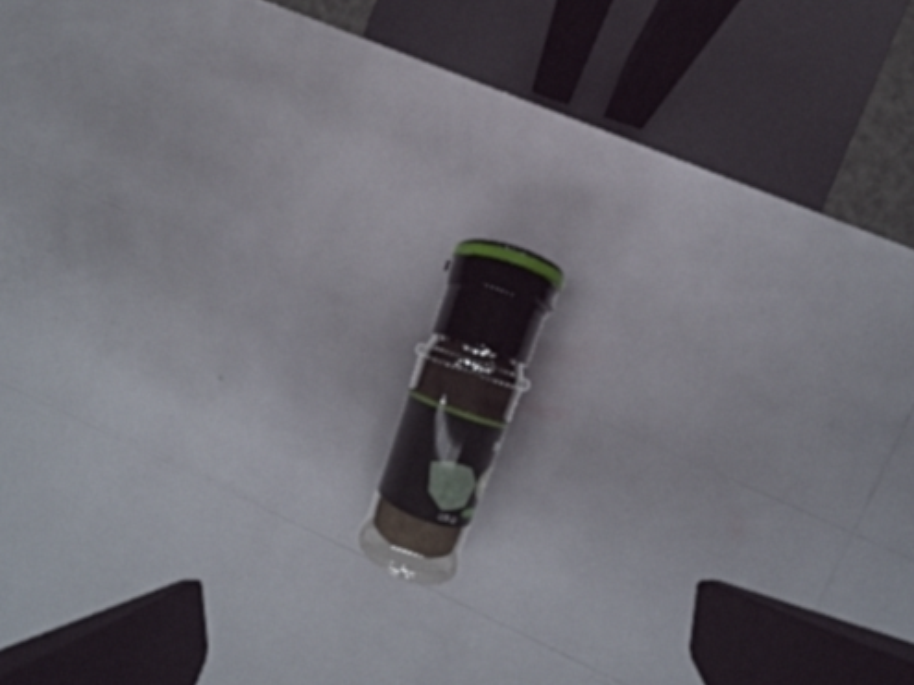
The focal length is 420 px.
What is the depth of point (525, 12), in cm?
52.5
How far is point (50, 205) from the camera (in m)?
0.187
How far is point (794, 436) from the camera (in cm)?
16.2
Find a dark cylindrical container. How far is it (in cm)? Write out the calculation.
Location: (510, 283)
Endpoints: (399, 579), (514, 245)
Size in the image = sqrt((514 - 399)^2 + (579 - 245)^2) = 353 px
Real size: about 11.1 cm
Depth = focal length * real size / size in the image = 420 * 11.1 / 353 = 13.2 cm
